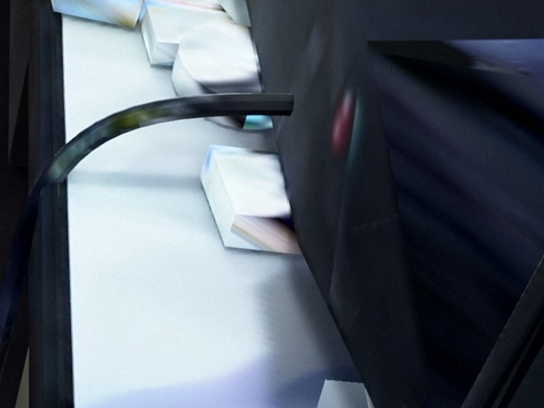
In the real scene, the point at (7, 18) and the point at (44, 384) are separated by 157.6 cm, point to point.
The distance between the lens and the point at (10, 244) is 153.3 cm.
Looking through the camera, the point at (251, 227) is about 35.9 cm away.
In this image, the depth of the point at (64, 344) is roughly 32.4 cm.
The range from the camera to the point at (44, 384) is 31.7 cm.
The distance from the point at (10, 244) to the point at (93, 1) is 114.3 cm.
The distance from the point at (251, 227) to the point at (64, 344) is 6.0 cm.
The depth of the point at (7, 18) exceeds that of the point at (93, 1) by 142.4 cm.
